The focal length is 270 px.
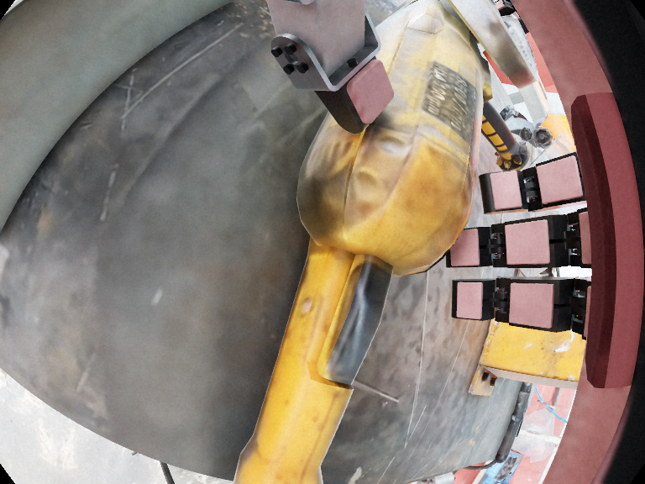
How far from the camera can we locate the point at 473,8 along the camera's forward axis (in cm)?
11.6

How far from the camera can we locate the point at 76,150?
0.102m

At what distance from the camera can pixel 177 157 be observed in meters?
0.137

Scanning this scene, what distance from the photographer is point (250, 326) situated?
0.155 metres

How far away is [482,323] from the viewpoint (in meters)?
0.319

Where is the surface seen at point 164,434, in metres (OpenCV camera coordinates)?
(-0.097, 0.118, 0.116)

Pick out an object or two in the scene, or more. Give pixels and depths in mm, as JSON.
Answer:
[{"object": "yellow angle grinder", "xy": [403, 157], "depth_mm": 108}]

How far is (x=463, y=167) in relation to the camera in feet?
0.368

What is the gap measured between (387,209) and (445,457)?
39.7 centimetres

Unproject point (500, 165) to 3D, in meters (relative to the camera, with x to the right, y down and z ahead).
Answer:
(0.245, -0.105, 0.306)

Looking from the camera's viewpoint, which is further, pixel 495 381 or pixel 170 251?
pixel 495 381

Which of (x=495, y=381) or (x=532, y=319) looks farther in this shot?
(x=495, y=381)

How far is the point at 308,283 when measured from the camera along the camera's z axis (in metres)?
0.149

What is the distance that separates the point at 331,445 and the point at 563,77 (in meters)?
0.245

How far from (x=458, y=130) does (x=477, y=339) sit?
30.7 centimetres

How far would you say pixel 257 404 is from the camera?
0.151 m

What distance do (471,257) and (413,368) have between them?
5.43 inches

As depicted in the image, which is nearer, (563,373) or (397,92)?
(397,92)
